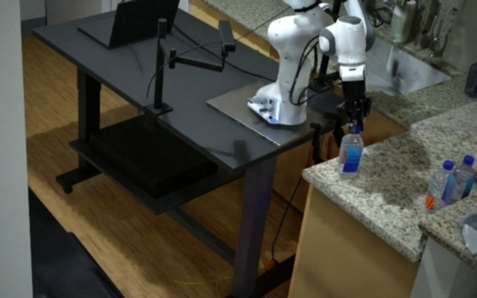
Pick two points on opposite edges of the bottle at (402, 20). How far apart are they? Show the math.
Actual size: about 8.7 cm
Edge pixels: (392, 18), (411, 23)
Apparent size = sqrt((411 - 392)^2 + (23 - 18)^2) = 20 px
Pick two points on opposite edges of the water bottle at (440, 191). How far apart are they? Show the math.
Actual size: about 7.4 cm
Edge pixels: (428, 187), (452, 195)
Apparent size = sqrt((452 - 428)^2 + (195 - 187)^2) = 25 px
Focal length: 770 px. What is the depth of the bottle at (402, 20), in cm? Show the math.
Depth = focal length * actual size / apparent size = 770 * 8.7 / 20 = 334.9 cm
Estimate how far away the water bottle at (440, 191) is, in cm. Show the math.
Depth = focal length * actual size / apparent size = 770 * 7.4 / 25 = 227.9 cm
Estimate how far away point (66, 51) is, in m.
3.108
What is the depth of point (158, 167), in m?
3.299
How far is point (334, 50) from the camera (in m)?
2.342
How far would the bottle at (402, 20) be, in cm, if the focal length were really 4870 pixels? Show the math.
Depth = focal length * actual size / apparent size = 4870 * 8.7 / 20 = 2118.4 cm
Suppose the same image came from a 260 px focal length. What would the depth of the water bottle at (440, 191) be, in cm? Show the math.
Depth = focal length * actual size / apparent size = 260 * 7.4 / 25 = 77.0 cm
